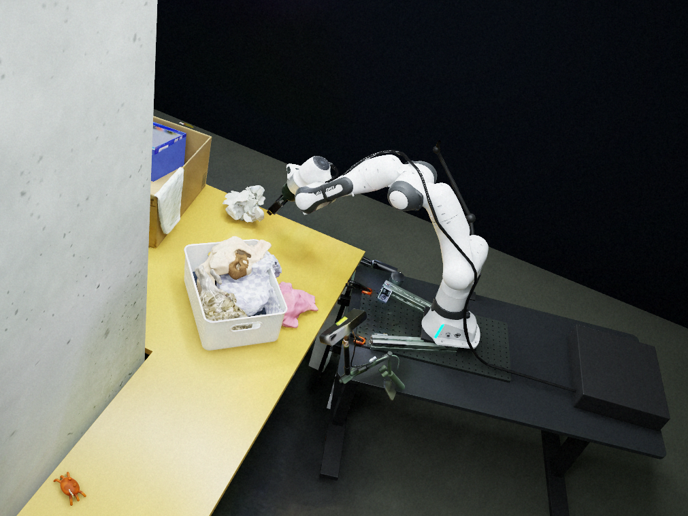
Prompt: Which of the white basket @ (210, 331) and the small orange toy @ (67, 484) is the camera farther from?
Response: The white basket

Prompt: Estimate the distance between the camera and the control box @ (602, 374). In m, please.
Response: 2.65 m

Prompt: Tell me the distance between the camera and the brown cardboard box @ (191, 171). In m, please.
Response: 2.85 m

Prompt: Tell me the distance between the camera and the white towel @ (244, 207). In m, please.
Response: 2.91 m

Prompt: Say which is more distant from the camera: the spot at pixel (533, 303) or the spot at pixel (569, 495).
Response: The spot at pixel (533, 303)

Prompt: How far is it from the brown cardboard box @ (191, 171) over to the small orange toy @ (67, 484) (m)?
Response: 1.32 m

Prompt: what's the gap in depth from the spot at pixel (337, 191) to the spot at pixel (574, 465)
In m, please.
Response: 0.86 m

Prompt: How far are the white basket @ (210, 331) and the white towel @ (244, 207) from each other (m)?
Response: 0.70 m

